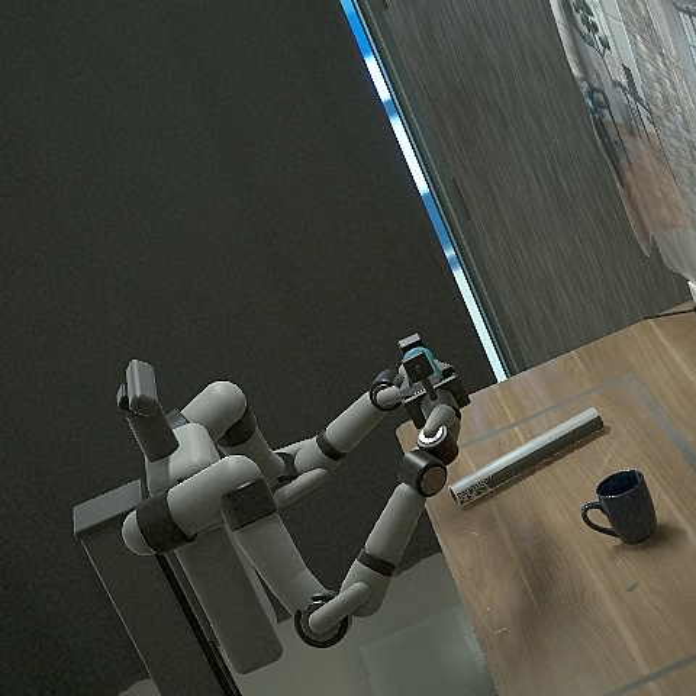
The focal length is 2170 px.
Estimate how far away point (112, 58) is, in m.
5.189
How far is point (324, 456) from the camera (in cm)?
400.1
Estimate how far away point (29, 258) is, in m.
5.319
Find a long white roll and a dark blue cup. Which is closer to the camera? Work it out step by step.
Long white roll: at (483, 477), depth ≈ 399.1 cm
Dark blue cup: at (627, 511), depth ≈ 360.0 cm
Compare the depths: 360.0 < 399.1
Answer: dark blue cup
